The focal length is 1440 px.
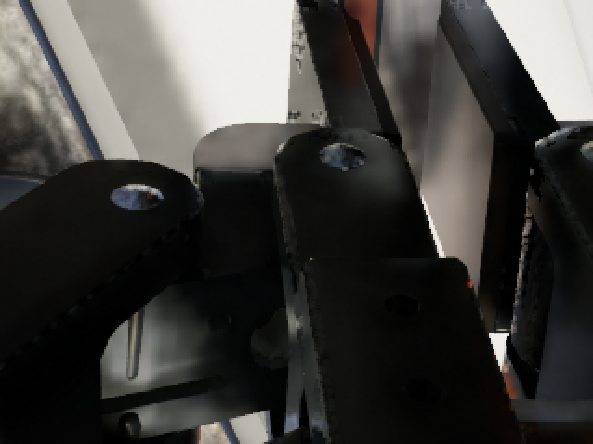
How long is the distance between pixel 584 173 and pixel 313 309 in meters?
0.037

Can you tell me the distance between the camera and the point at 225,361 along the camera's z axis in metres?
0.123

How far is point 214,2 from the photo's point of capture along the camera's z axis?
1.608ft

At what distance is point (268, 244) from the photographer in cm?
12.4

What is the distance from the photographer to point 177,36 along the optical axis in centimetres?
49.5

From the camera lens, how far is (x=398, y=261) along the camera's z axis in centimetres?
10.3

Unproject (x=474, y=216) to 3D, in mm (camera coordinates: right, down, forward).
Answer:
(17, -1, 144)

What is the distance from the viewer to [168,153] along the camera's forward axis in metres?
0.518

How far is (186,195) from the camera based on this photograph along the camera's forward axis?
119 mm

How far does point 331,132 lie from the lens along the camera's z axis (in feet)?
0.421

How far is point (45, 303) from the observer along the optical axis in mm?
105

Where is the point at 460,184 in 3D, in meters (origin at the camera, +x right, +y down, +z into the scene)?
(0.017, -0.004, 0.150)

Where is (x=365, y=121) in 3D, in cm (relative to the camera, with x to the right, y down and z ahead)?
(0.6, -1.0, 13.7)
